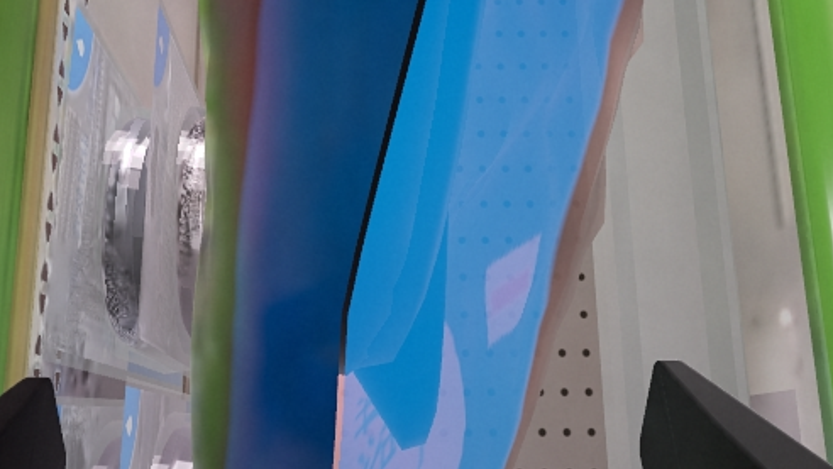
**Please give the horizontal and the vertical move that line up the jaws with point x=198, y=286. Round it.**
2 cm left and 1 cm up.

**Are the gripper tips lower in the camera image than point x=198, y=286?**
Yes.

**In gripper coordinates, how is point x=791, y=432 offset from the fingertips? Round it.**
17 cm right, 21 cm down and 20 cm forward.

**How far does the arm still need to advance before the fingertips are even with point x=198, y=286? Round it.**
Approximately 1 cm.

